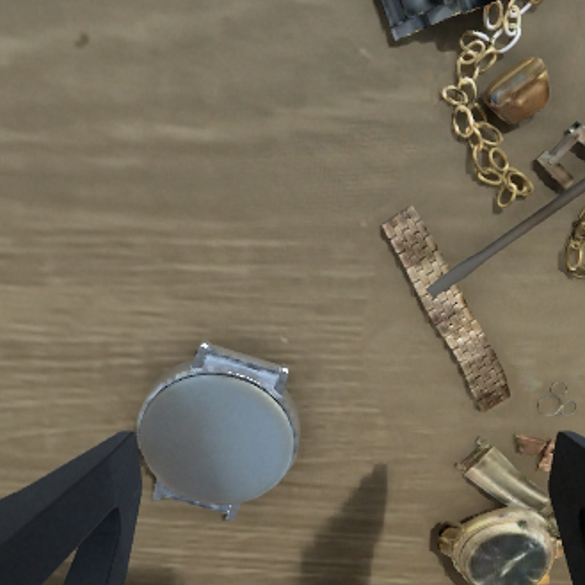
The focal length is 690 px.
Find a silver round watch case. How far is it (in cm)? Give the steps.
Position in the image: (232, 440)
Edge pixels: (138, 440), (293, 440)
Apparent size = 293 - 138 = 155 px
Physical size: about 4.5 cm
Depth = focal length * physical size / apparent size = 690 * 4.5 / 155 = 20.0 cm
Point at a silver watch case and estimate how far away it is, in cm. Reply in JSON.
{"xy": [201, 361], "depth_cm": 19.2}
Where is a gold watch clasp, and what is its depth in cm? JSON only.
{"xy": [514, 486], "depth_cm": 21.1}
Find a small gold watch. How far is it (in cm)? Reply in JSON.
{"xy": [527, 546], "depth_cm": 21.2}
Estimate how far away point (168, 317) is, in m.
0.20
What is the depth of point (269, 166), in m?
0.18
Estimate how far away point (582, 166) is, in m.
0.18
